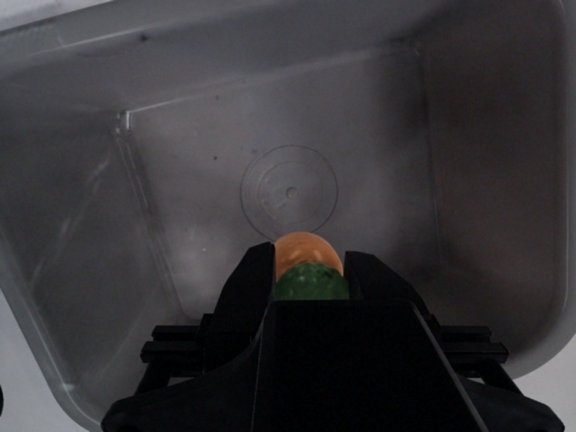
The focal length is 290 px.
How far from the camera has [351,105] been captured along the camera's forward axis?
0.168 meters

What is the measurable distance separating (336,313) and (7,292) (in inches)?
5.74

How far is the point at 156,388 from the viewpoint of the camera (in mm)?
73

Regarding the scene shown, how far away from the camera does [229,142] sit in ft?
0.569

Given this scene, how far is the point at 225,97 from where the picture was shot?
0.168 meters

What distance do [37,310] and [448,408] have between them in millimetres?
157

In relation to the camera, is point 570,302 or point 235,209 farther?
point 235,209

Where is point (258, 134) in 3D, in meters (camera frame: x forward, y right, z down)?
(0.172, -0.018, -0.048)

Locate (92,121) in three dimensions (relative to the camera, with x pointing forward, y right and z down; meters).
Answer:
(0.157, -0.106, -0.051)

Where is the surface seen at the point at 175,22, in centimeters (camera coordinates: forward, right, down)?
(9.9, -3.8, -6.6)

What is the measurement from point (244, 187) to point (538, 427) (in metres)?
0.156

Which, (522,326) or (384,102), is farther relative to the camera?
(384,102)

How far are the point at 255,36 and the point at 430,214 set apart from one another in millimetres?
142

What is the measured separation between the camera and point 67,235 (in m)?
0.140

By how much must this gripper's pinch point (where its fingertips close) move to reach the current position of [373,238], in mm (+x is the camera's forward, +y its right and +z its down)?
(62, 46, -8)

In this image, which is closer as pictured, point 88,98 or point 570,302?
point 570,302

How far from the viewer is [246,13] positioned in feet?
0.327

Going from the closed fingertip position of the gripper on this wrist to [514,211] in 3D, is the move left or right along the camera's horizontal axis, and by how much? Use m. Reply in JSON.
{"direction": "right", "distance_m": 0.095}

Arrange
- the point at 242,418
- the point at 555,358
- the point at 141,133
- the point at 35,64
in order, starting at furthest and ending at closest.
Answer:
the point at 141,133
the point at 555,358
the point at 35,64
the point at 242,418

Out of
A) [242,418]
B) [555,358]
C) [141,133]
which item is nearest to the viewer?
[242,418]

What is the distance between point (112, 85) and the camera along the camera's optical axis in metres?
0.136

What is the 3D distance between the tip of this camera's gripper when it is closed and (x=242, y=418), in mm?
68

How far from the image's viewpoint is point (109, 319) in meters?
0.154

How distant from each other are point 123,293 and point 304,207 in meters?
0.116

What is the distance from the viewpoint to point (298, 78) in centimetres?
16.5

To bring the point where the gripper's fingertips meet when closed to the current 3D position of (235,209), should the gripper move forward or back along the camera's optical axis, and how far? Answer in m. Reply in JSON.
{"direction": "forward", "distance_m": 0.059}

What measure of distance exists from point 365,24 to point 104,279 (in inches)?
7.06
